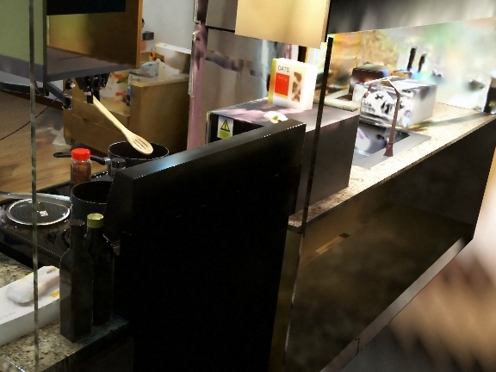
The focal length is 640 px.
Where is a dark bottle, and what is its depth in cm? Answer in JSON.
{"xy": [75, 321], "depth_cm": 136.2}
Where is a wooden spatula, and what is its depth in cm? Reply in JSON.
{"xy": [130, 137], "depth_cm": 190.7}
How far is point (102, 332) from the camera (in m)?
1.429
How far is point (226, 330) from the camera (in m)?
1.935
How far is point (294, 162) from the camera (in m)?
1.946
